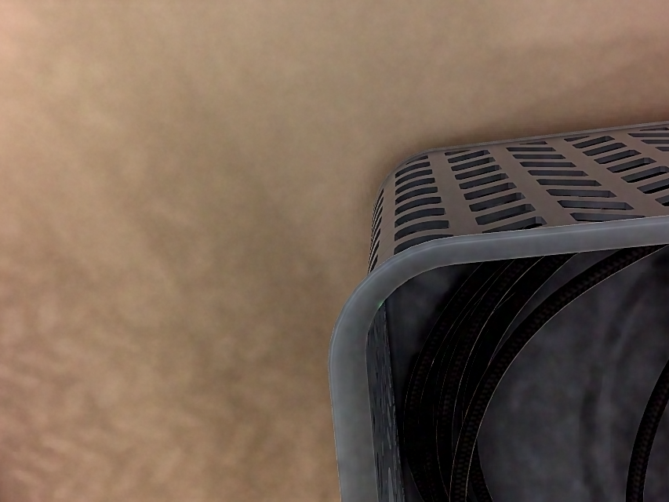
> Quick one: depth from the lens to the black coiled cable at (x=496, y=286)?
That's 26.4 cm.
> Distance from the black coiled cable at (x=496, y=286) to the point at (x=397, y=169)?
It's about 4.5 cm.
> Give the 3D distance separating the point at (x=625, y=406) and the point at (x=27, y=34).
22.1 cm
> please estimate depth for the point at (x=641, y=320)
It's roughly 28.8 cm from the lens.
